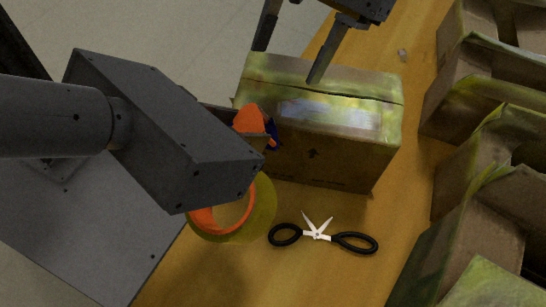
Order the spot at pixel 456,26 and the black handled scissors seen at 293,226 by distance to the camera: which is closest?
Answer:
the black handled scissors seen at 293,226
depth from camera for the spot at pixel 55,257
A rough figure will do. Spell it out.
Answer:
eighty-eight centimetres
Looking at this photo, what's the depth of the spot at pixel 361,165? A rough figure will do. Spell it out.
Answer:
fifty-two centimetres
How far away does the spot at pixel 310,123 sit from the point where this was shot? A rough figure will do. Spell it out.
Answer:
forty-eight centimetres
